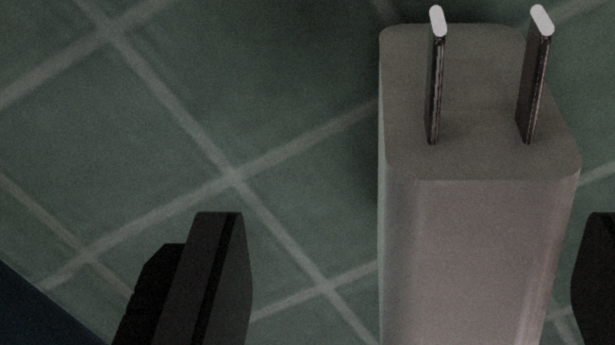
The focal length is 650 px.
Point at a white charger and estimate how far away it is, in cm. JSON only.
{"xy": [491, 270], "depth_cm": 8.9}
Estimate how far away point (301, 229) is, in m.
0.152
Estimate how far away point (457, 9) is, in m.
0.120
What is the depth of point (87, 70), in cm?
12.7
